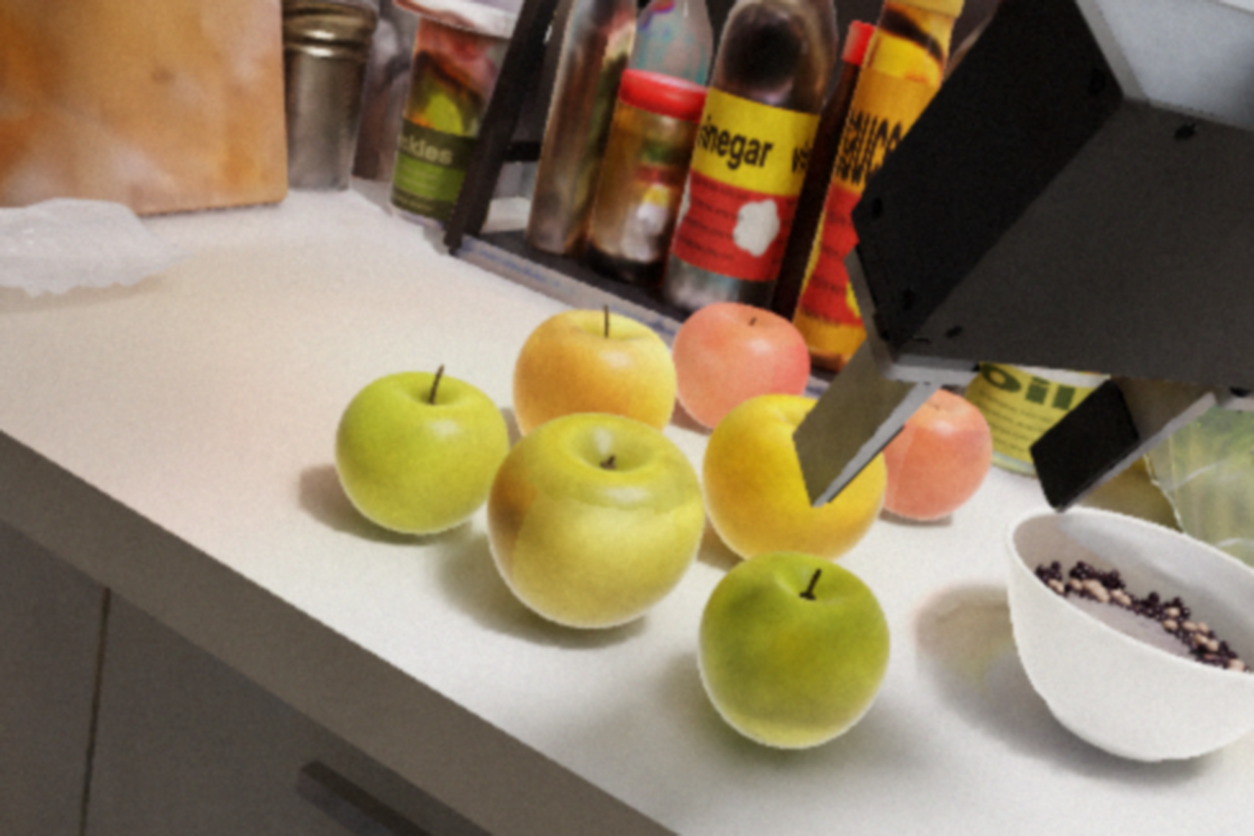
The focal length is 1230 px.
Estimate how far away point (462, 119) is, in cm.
88.5
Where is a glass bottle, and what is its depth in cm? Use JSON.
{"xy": [570, 114], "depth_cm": 83.6}
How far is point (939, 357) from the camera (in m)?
0.287
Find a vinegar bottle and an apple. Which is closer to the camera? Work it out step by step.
Vinegar bottle: pixel (775, 124), depth ≈ 76.8 cm
Apple: pixel (609, 509), depth ≈ 41.5 cm
Compare the depths: 41.5 < 76.8
Closer: apple
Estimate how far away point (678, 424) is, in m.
0.666
